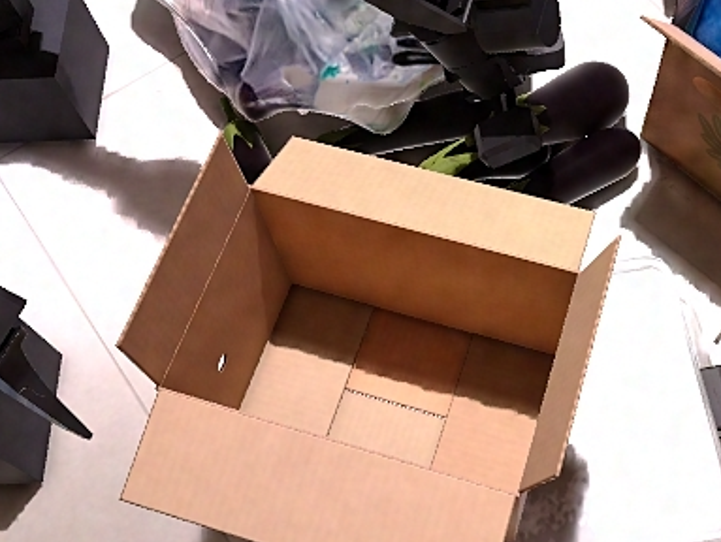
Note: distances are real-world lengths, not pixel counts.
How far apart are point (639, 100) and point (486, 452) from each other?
513 mm

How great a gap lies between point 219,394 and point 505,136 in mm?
358

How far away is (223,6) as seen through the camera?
1.08m

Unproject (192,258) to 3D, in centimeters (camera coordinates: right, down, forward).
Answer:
(-12.7, -1.0, 76.3)

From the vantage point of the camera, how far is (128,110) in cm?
124.3

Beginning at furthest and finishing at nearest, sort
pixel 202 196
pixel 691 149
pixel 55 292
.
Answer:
pixel 55 292, pixel 691 149, pixel 202 196

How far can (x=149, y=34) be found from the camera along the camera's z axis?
129.0 cm

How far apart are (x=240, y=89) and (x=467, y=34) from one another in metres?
0.32

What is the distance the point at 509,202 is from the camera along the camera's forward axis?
0.83m

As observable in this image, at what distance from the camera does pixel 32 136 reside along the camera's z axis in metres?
1.23

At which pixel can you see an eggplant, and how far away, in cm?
(599,96), 107.2 cm

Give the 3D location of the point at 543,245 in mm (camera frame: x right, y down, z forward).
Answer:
(150, -21, 786)

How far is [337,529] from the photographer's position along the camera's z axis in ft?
2.34

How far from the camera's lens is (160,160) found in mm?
1205

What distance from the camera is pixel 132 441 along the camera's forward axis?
1059 millimetres

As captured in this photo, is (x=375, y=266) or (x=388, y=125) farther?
(x=388, y=125)

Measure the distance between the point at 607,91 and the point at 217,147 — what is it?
1.701 ft

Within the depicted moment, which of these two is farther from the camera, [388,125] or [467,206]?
[388,125]

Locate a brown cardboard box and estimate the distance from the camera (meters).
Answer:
[492,273], 0.819 meters
